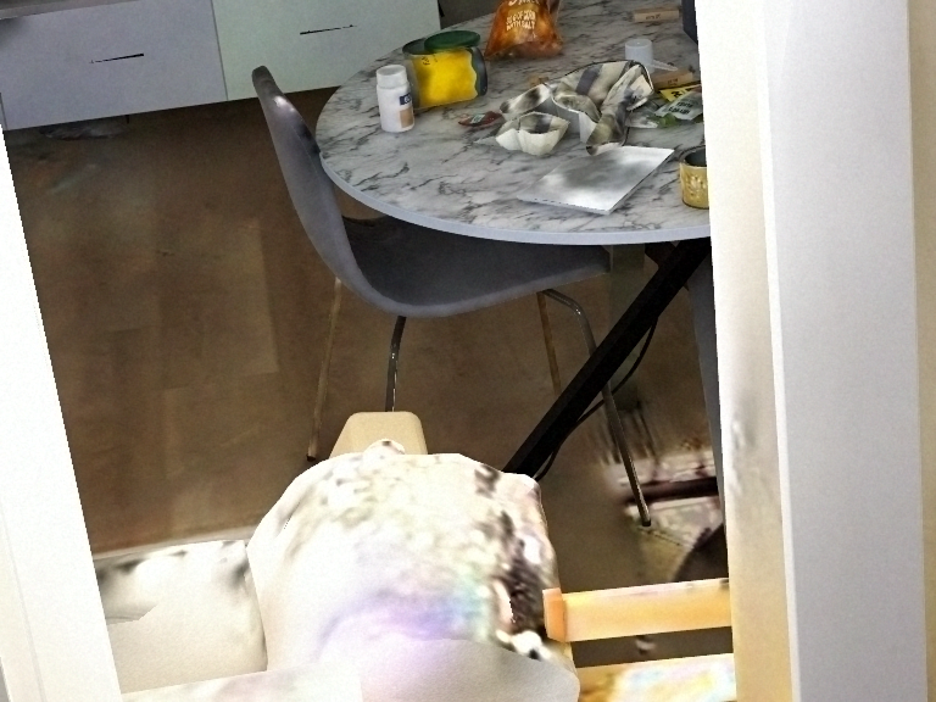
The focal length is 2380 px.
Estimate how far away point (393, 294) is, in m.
3.795
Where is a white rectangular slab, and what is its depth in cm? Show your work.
Position in the image: (606, 189)
Edge pixels: (532, 202), (661, 168)
Span in the image = √((661 − 532)² + (202 − 168)²) = 133 px
Actual span ≈ 20.0 cm
Distance from the camera = focal length × actual span ÷ span in the image = 2380 × 20.0 ÷ 133 = 357.9 cm
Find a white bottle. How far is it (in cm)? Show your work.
Position in the image: (391, 117)
Edge pixels: (393, 86), (398, 132)
Span in the image = √((398 − 393)² + (132 − 86)²) = 46 px
Actual span ≈ 7.4 cm
Distance from the camera = focal length × actual span ÷ span in the image = 2380 × 7.4 ÷ 46 = 382.9 cm
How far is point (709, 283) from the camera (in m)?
3.802
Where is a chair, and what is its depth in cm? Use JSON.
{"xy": [384, 274], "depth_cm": 389.9}
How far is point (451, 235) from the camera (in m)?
4.026
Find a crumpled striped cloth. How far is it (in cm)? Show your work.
Position in the image: (535, 117)
Edge pixels: (491, 144), (653, 88)
Span in the image = √((653 − 491)² + (144 − 88)²) = 171 px
Actual span ≈ 26.3 cm
Distance from the camera = focal length × actual span ÷ span in the image = 2380 × 26.3 ÷ 171 = 366.0 cm
